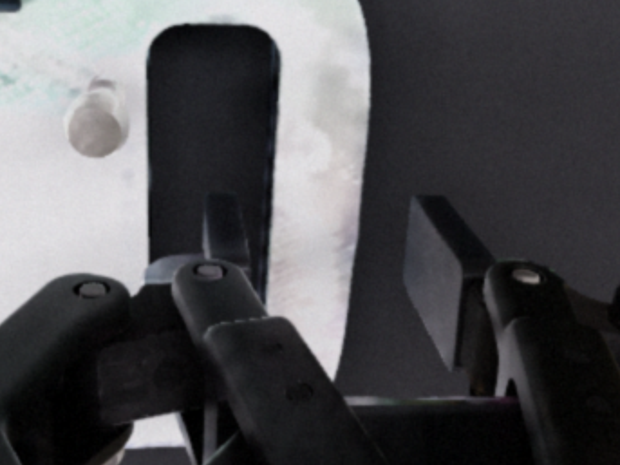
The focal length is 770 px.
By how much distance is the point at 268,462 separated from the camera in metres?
0.081

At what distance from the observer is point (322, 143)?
170mm

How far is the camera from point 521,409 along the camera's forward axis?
102 mm

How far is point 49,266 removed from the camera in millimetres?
174

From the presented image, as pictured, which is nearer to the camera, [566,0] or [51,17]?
[51,17]

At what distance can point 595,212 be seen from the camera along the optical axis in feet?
0.698

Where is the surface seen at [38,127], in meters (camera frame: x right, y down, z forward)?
(-0.058, -0.022, 0.158)

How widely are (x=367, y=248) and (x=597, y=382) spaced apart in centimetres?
11.3

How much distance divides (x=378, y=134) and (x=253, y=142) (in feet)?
0.101

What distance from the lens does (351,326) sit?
220 mm

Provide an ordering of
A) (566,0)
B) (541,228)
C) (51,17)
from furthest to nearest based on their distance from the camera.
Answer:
(541,228) → (566,0) → (51,17)

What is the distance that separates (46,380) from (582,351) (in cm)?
6.8

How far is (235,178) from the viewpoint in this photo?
0.632ft

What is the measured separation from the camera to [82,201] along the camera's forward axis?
0.168 metres

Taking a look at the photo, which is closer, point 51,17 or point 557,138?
point 51,17

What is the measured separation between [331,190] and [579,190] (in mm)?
72

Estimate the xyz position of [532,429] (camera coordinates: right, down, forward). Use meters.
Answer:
(0.025, 0.022, 0.093)

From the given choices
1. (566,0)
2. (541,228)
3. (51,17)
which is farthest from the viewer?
(541,228)

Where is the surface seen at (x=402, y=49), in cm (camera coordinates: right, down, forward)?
(2.1, -4.3, 18.3)

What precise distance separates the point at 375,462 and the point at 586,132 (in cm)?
14.5

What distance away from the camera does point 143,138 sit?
6.40 inches

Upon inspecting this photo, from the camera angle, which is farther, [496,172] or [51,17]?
[496,172]

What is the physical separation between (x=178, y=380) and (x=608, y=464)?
0.063 m
